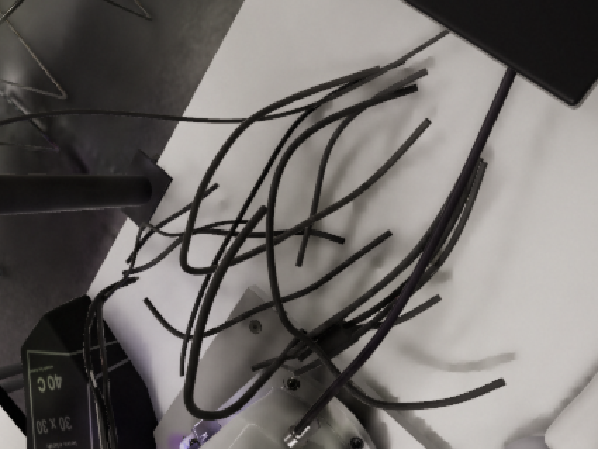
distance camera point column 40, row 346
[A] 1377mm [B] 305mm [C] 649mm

C

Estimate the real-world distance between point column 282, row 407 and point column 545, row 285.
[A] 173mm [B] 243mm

B

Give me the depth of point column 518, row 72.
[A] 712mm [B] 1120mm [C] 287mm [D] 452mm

D

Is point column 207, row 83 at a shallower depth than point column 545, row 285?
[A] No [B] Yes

A

